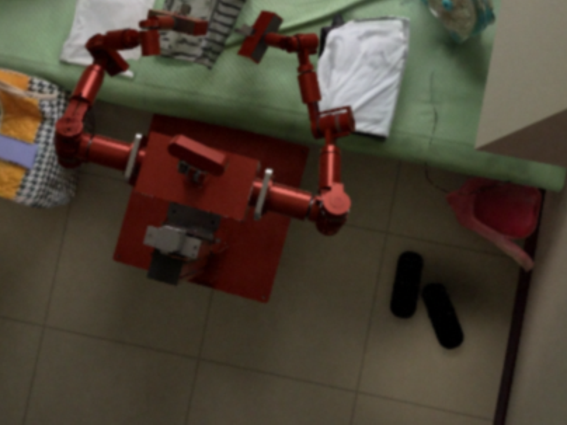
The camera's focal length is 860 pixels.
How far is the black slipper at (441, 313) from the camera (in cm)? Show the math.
Actual size ≈ 25.2 cm
Edges: (429, 283), (456, 347)
Size in the image = √((456 − 429)² + (347 − 283)²) = 69 px
Distance = focal length × actual size ÷ size in the image = 860 × 25.2 ÷ 69 = 314.1 cm
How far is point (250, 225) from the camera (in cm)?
298.0
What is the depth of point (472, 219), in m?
2.913
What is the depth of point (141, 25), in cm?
233.4
